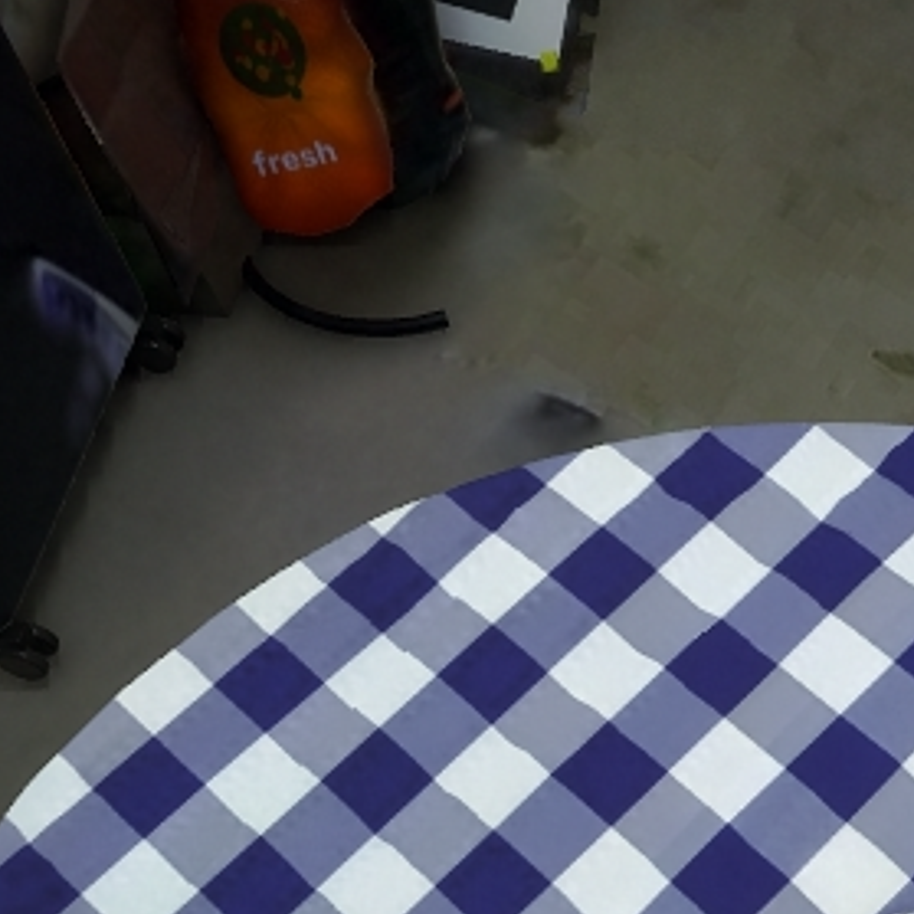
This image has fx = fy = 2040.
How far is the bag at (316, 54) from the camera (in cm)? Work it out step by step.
Real size ≈ 24.9 cm
Edges: (196, 91), (438, 18)
Size in pixels = √((438 - 196)² + (91 - 18)²) = 253 px
Distance from the camera = focal length · real size / size in pixels = 2040 · 24.9 / 253 = 200.8 cm
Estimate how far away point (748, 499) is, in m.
1.098
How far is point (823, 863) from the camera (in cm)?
99.3
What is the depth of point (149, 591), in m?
2.009
